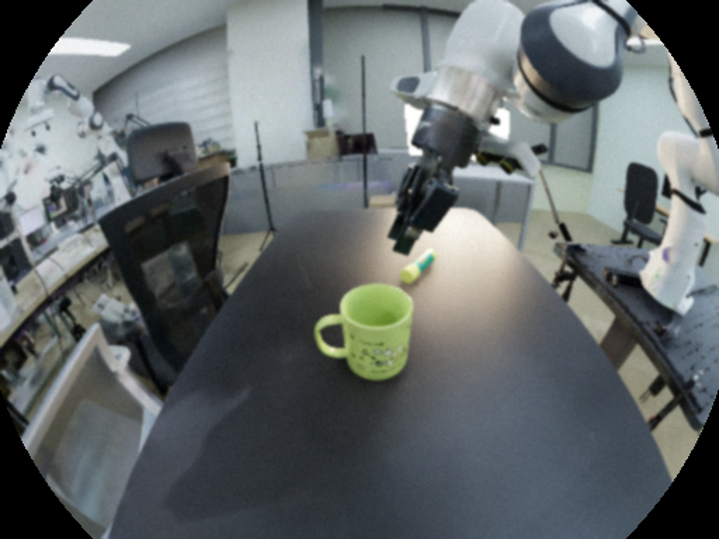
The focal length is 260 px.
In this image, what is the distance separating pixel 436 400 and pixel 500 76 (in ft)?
1.26

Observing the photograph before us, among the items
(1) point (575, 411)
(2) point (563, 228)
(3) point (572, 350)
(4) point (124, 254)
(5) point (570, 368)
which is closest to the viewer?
(1) point (575, 411)

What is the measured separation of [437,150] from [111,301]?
36.21 inches

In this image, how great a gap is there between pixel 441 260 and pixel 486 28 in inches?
18.88

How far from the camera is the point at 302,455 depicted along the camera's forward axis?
228 millimetres

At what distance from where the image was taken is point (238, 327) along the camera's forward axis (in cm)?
41.2

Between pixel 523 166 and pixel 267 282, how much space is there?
1.651 ft

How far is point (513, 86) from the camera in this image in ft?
0.67

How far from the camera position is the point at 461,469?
201mm

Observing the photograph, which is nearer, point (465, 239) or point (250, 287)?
point (250, 287)

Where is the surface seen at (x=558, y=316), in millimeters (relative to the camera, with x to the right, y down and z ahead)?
(370, 88, 383)

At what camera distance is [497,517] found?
0.474 ft

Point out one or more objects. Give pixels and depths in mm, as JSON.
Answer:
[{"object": "mug", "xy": [368, 331], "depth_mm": 271}]

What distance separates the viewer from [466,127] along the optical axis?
231 millimetres

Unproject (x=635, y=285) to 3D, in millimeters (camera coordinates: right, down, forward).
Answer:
(726, 42, 409)

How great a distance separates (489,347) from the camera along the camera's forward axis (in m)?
0.35

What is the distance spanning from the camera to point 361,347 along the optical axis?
289 mm

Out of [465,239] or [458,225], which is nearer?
[465,239]
